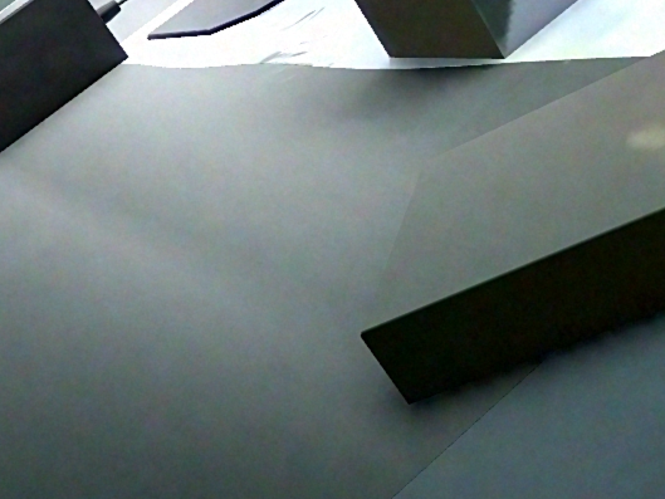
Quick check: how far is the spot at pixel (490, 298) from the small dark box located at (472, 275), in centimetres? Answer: About 1.0cm
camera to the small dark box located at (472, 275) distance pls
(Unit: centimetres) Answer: About 35.3cm
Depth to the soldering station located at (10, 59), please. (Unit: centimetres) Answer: About 125.7cm
